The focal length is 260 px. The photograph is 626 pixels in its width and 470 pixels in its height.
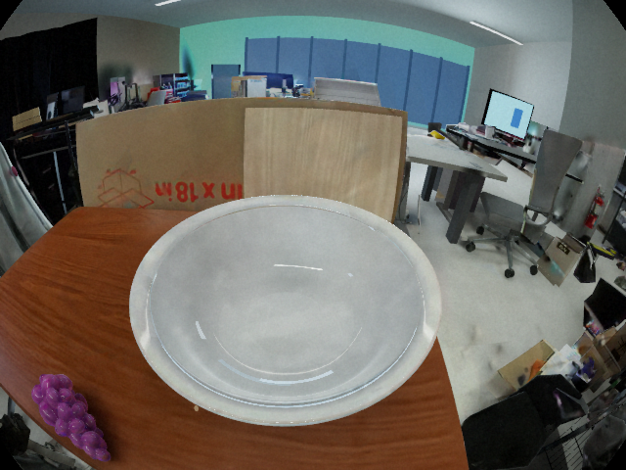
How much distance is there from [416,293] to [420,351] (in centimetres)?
5.2

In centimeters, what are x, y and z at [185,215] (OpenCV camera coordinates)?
(-18.8, -2.8, 34.6)

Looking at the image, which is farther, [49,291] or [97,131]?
[97,131]

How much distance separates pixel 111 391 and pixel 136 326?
3.73 inches

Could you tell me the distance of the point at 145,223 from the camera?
323mm

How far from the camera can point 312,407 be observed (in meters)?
0.091

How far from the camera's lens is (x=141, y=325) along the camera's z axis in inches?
4.45

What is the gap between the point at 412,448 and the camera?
0.120 meters

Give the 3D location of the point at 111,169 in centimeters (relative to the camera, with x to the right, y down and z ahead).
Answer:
(-35.8, -11.6, 35.1)

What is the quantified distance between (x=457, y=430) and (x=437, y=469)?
3.4cm

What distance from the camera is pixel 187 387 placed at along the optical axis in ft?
0.294

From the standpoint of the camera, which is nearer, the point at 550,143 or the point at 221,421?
the point at 221,421

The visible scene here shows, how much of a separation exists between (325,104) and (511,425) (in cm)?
103.5

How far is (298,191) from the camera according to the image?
13.86 inches

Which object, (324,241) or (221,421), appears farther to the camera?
(324,241)

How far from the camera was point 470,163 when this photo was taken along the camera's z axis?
1421 mm

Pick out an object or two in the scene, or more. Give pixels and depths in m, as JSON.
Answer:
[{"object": "white bowl", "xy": [331, 318], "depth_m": 0.210}, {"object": "rucksack", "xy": [502, 433], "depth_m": 0.500}, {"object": "brown cardboard sheet", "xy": [176, 171], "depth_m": 0.351}, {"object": "grey chair", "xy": [559, 144], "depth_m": 0.892}, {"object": "purple grapes", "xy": [77, 405], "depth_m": 0.090}]

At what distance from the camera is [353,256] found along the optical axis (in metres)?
0.233
